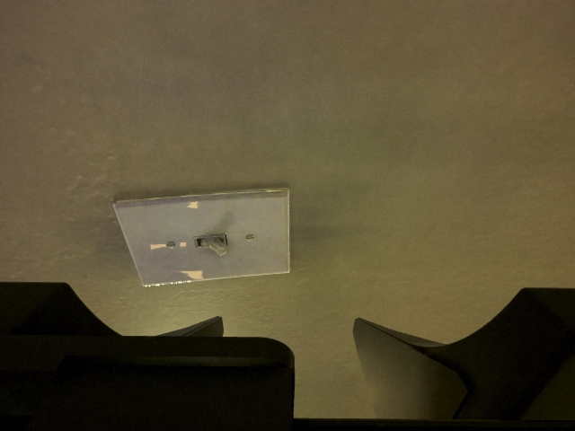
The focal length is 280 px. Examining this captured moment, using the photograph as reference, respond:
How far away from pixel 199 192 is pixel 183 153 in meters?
0.030

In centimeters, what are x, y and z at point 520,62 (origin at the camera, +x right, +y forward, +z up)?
(15.0, 18.3, 9.9)

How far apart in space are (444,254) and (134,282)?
275mm

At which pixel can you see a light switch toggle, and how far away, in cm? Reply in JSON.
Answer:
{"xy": [219, 245], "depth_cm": 21.4}

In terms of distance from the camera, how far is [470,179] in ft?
0.738

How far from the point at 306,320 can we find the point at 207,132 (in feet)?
0.673

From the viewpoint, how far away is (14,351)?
0.037 metres

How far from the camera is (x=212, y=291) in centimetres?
25.3

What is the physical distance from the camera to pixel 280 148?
0.194 meters

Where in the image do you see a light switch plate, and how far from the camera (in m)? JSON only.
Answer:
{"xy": [249, 246], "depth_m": 0.230}

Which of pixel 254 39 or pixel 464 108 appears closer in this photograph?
pixel 254 39

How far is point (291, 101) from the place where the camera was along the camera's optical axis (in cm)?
17.9

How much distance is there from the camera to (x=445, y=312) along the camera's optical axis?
0.312 meters

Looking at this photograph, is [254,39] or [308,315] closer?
[254,39]

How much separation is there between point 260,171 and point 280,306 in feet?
0.460

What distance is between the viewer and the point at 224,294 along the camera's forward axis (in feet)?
0.842

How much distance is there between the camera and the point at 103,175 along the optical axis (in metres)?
0.188

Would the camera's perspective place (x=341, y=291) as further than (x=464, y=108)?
Yes

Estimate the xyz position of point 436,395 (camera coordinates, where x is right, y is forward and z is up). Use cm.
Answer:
(4.0, 7.6, -4.8)
